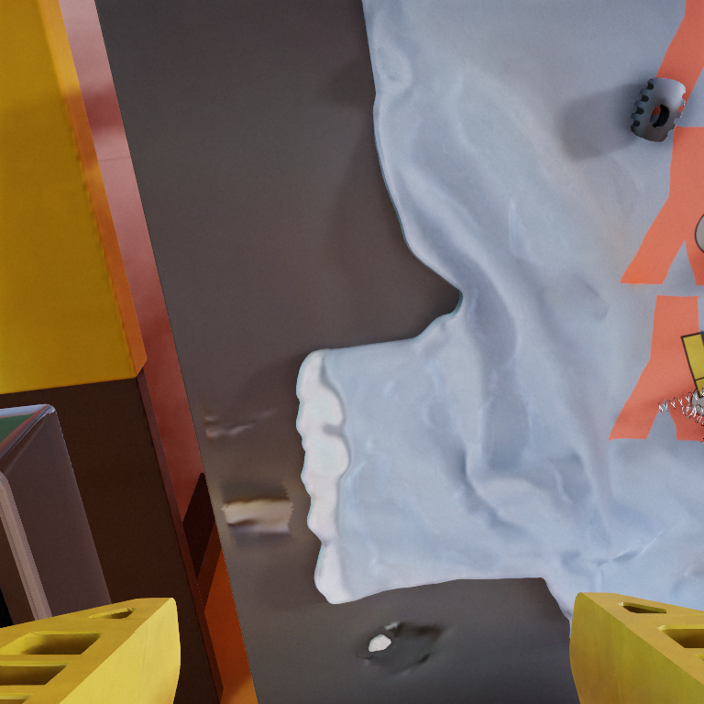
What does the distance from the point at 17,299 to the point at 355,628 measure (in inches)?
11.59

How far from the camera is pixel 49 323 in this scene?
1.689 ft

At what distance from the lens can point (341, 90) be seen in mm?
290

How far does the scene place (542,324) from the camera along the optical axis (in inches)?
12.32

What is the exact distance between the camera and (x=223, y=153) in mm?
299

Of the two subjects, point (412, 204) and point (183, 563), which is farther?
point (183, 563)

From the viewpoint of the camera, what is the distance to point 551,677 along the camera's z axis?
1.272 ft

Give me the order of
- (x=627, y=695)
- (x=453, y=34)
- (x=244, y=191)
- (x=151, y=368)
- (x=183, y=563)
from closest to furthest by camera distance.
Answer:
(x=627, y=695)
(x=453, y=34)
(x=244, y=191)
(x=183, y=563)
(x=151, y=368)

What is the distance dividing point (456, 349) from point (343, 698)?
190mm

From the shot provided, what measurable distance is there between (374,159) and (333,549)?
0.543 feet

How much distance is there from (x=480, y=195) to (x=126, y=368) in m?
0.30

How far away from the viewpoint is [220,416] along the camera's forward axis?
339mm

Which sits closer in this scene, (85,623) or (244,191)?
(85,623)

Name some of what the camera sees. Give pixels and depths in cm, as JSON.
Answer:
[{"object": "dark grey housing", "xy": [655, 95], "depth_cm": 27.8}]

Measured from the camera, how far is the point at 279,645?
1.256 feet

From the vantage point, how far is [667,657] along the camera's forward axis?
100mm

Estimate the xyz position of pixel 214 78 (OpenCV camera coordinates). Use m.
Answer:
(-0.048, -0.097, 0.289)

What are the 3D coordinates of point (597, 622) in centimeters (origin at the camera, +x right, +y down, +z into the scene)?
(3.7, 4.1, 12.5)
